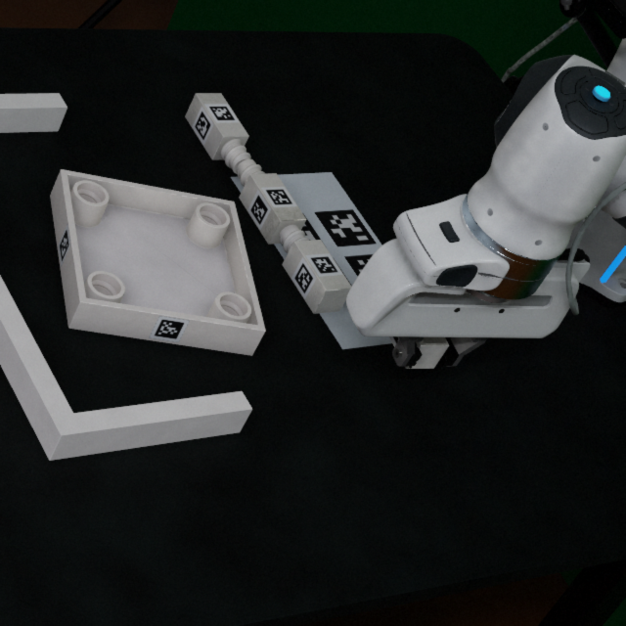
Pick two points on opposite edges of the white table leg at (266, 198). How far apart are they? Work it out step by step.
Physical size: about 4.1 cm
Edge pixels: (247, 211), (285, 187)
Size in pixels = sqrt((285 - 247)^2 + (211 - 187)^2) = 45 px
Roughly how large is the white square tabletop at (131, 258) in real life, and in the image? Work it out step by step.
Physical size: about 16.9 cm
Edge pixels: (57, 247), (253, 277)
Size in pixels = sqrt((253 - 57)^2 + (277 - 247)^2) = 198 px
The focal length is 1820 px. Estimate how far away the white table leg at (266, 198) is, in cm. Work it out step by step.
Depth = focal length * physical size / size in pixels = 1820 * 4.1 / 45 = 165.8 cm
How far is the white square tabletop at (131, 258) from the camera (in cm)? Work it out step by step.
Depth = focal length * physical size / size in pixels = 1820 * 16.9 / 198 = 155.3 cm
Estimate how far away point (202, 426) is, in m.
1.43
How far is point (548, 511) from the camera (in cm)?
154.4
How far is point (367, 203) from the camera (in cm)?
176.2
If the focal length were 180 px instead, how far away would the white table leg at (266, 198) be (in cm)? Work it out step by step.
Depth = focal length * physical size / size in pixels = 180 * 4.1 / 45 = 16.4 cm
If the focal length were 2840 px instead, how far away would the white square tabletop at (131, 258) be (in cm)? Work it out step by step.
Depth = focal length * physical size / size in pixels = 2840 * 16.9 / 198 = 242.4 cm
